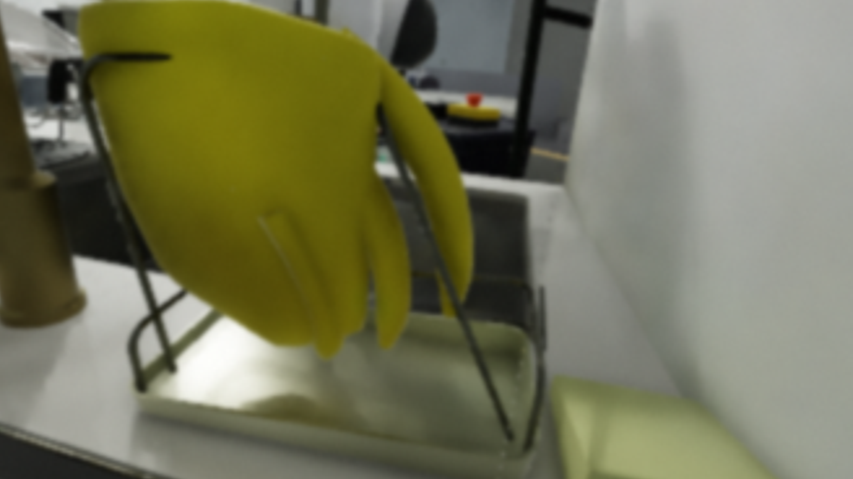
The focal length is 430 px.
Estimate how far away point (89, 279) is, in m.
0.329
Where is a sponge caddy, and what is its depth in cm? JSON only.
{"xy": [354, 404], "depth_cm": 22.5}
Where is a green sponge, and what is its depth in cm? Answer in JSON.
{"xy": [669, 449], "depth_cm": 18.2}
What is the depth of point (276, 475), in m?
0.188
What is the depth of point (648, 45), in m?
0.378
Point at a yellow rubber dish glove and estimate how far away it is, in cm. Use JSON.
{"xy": [308, 199], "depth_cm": 17.8}
